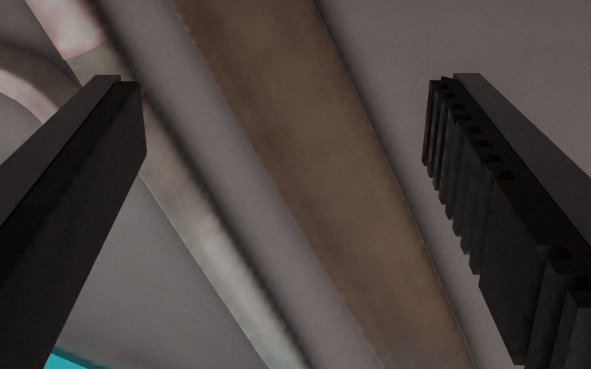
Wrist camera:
**Question:** What's the distance to pixel column 247, row 297 from the camera position? Reply in plain English.
**Answer:** Depth: 0.181 m.

**Question:** By how much does the camera's distance to pixel column 289, row 196 exceed its distance to pixel column 31, row 185? Reply in plain English.
**Answer:** About 0.102 m further away.

**Question:** Determine whether pixel column 527, row 139 is positioned farther from the camera than pixel column 344, row 244.
**Answer:** No.

**Question:** From where this photo was taken, how far away is pixel column 476, row 132? Reply in plain English.
**Answer:** Around 0.076 m.

**Question:** What's the straight distance from pixel column 344, row 244 over to pixel column 289, row 196? Reply in plain English.
**Answer:** approx 0.020 m

